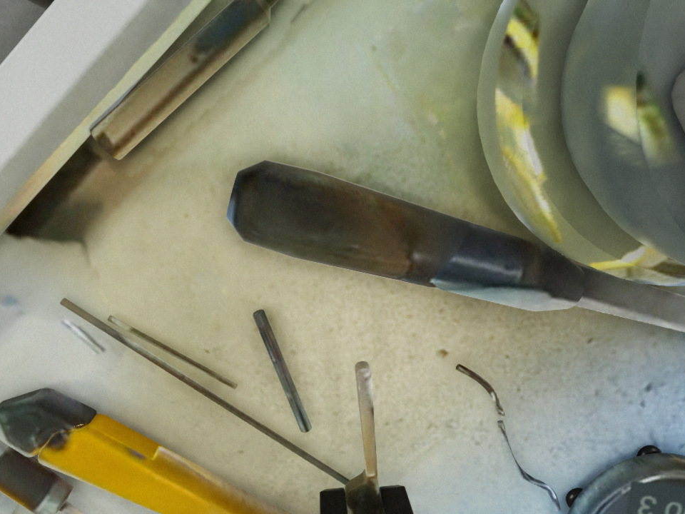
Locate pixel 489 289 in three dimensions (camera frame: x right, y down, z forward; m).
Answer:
(0.049, 0.011, 0.173)

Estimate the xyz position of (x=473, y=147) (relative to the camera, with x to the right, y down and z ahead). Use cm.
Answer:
(4.6, -3.9, 18.2)

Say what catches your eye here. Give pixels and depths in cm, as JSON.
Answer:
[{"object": "yellow paint brush", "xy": [76, 436], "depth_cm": 18.4}, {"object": "short dark grey rod", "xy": [280, 370], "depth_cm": 19.0}, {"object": "small cylinder", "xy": [28, 490], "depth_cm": 18.2}, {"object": "thin metal rod", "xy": [275, 435], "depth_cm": 19.9}]

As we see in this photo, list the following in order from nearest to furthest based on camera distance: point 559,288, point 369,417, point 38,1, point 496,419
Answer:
1. point 369,417
2. point 559,288
3. point 496,419
4. point 38,1

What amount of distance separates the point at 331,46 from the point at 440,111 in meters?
0.043

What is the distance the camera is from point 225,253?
0.183 metres

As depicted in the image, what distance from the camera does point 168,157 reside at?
173mm

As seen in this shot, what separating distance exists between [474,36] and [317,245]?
88 millimetres

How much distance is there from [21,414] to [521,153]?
0.626ft

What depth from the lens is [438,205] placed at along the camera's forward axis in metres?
0.185

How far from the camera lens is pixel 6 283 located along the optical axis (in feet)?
0.585

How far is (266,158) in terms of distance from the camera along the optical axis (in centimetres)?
17.6

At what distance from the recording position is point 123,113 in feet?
0.516

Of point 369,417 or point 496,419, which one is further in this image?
point 496,419

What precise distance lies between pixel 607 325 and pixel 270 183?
14.1 cm

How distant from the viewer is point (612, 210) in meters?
0.131

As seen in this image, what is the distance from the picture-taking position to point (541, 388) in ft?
0.675

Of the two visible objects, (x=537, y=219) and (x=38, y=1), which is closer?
(x=537, y=219)
